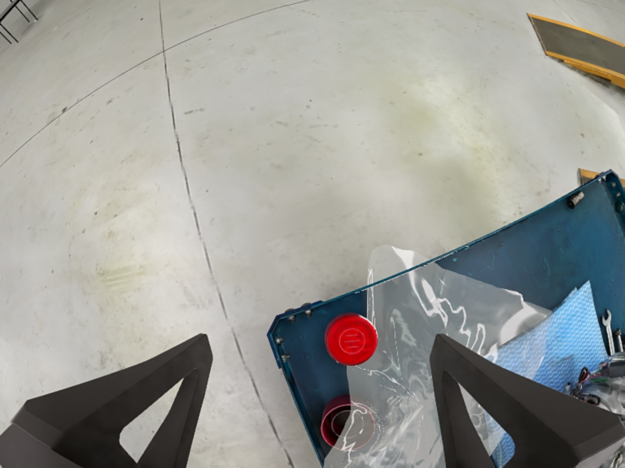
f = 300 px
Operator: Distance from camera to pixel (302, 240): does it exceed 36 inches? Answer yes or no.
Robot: Yes.
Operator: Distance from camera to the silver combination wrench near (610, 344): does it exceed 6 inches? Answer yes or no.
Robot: Yes.
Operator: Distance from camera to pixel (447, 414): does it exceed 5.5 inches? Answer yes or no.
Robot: No.
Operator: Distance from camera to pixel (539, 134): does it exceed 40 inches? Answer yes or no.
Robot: Yes.
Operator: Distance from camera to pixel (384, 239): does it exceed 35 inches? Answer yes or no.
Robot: Yes.
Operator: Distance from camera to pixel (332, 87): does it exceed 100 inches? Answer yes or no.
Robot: No.
